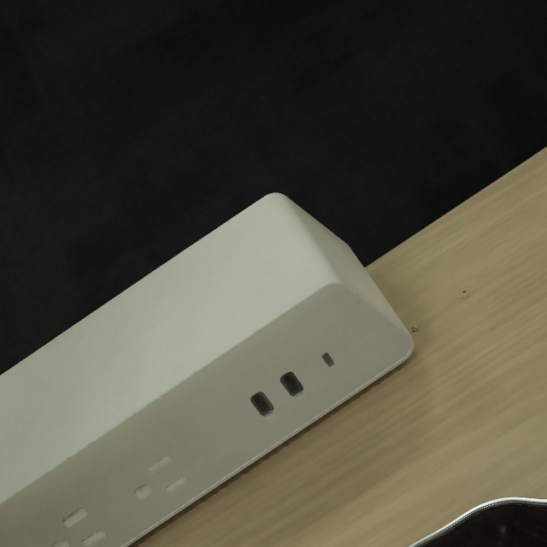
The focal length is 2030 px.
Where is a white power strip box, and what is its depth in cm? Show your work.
Location: (127, 454)
Opposite edges: (107, 302), (226, 480)
Span in the image = √((226 − 107)² + (480 − 302)²) = 214 px
True span ≈ 9.0 cm
Depth = focal length × true span ÷ span in the image = 2030 × 9.0 ÷ 214 = 85.4 cm
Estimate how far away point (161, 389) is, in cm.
77.4
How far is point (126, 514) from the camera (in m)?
0.80
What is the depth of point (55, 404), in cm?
80.2
